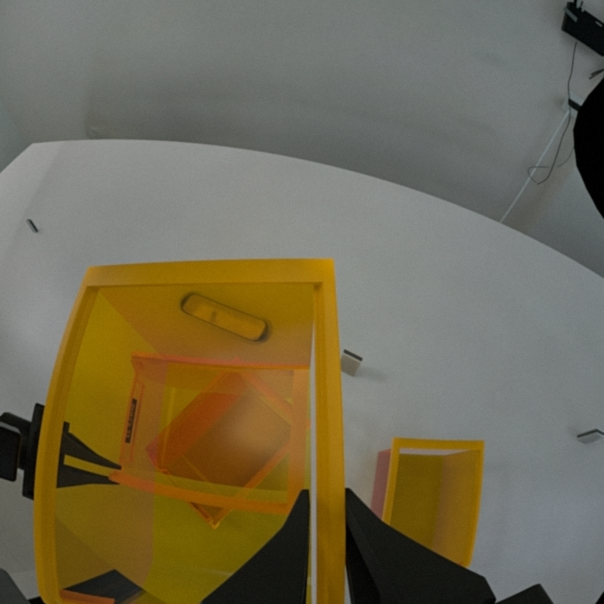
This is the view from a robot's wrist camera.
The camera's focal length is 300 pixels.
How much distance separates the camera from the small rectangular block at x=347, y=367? roughly 52.7 cm
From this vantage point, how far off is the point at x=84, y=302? roughly 13.9 cm
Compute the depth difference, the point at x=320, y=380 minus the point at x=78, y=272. roughly -54.9 cm
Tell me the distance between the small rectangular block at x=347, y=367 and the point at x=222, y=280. roughly 42.3 cm
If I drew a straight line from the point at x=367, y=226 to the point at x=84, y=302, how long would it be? roughly 69.5 cm
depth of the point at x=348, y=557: roughly 7.8 cm
